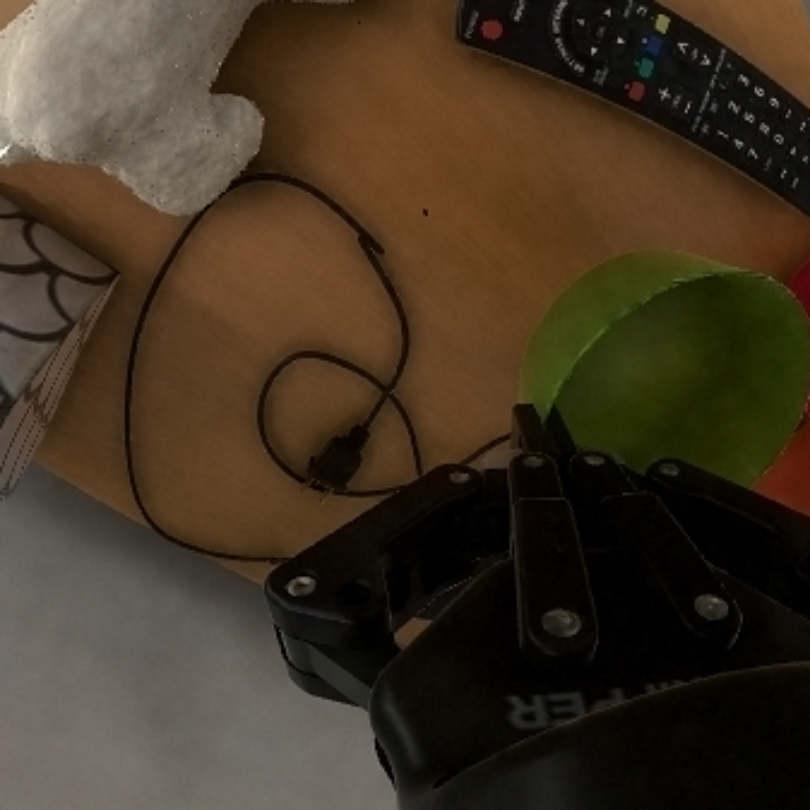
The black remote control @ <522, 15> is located 15.0 cm from the end effector's fingertips.
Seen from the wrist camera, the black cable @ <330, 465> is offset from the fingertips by 8.5 cm left.
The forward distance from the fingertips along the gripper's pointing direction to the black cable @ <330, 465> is 8.0 cm.
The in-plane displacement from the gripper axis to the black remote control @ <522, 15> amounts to 0.1 cm left and 14.4 cm up.
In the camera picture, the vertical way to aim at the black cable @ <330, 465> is down.
